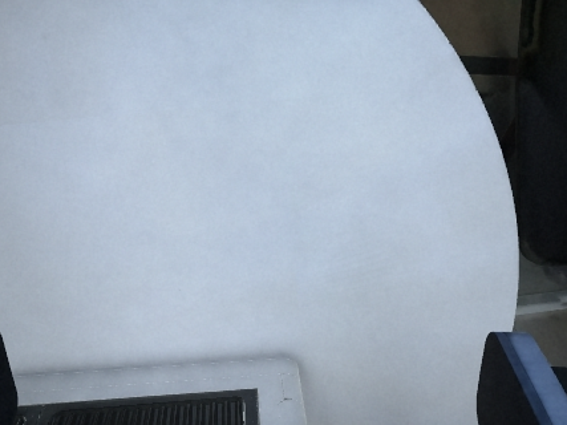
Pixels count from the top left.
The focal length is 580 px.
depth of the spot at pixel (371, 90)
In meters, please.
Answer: 0.493 m
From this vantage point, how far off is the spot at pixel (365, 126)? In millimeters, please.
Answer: 505 mm
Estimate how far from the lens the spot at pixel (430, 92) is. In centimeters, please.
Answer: 49.8 cm
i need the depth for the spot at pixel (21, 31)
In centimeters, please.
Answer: 45.2 cm
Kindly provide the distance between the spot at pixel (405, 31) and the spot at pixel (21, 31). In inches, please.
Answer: 12.0 in
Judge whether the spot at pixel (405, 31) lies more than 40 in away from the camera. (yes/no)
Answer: No
